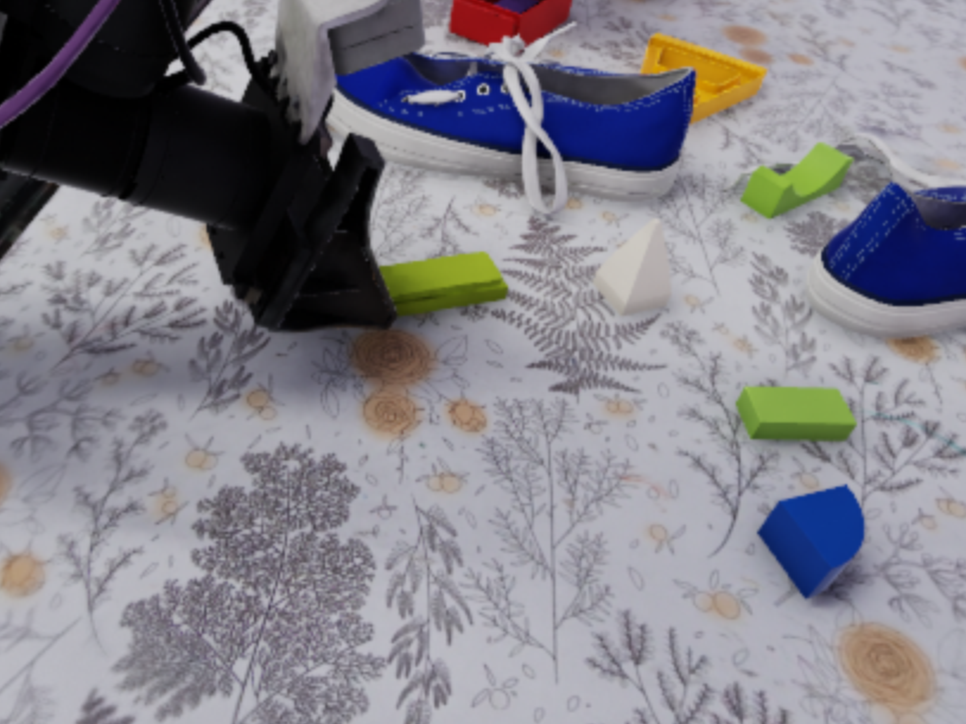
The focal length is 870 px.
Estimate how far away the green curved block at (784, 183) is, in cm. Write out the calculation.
Real size ≈ 7.8 cm
Endpoints: (743, 202), (847, 156)
Size in pixels = √((847 − 743)² + (202 − 156)²) = 114 px
Distance = focal length × real size / size in pixels = 870 × 7.8 / 114 = 59.5 cm
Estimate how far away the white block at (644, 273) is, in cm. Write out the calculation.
Real size ≈ 3.9 cm
Endpoints: (611, 303), (666, 255)
Size in pixels = √((666 − 611)² + (303 − 255)²) = 73 px
Distance = focal length × real size / size in pixels = 870 × 3.9 / 73 = 46.5 cm
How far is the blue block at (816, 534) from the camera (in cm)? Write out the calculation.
Real size ≈ 4.3 cm
Endpoints: (778, 562), (858, 504)
Size in pixels = √((858 − 778)² + (562 − 504)²) = 99 px
Distance = focal length × real size / size in pixels = 870 × 4.3 / 99 = 37.8 cm
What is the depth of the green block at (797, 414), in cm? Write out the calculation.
Real size ≈ 5.4 cm
Endpoints: (740, 414), (852, 414)
Size in pixels = 852 − 740 = 112 px
Distance = focal length × real size / size in pixels = 870 × 5.4 / 112 = 41.9 cm
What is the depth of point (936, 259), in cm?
47.9
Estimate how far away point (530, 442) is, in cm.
43.4
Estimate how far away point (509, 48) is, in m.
0.587
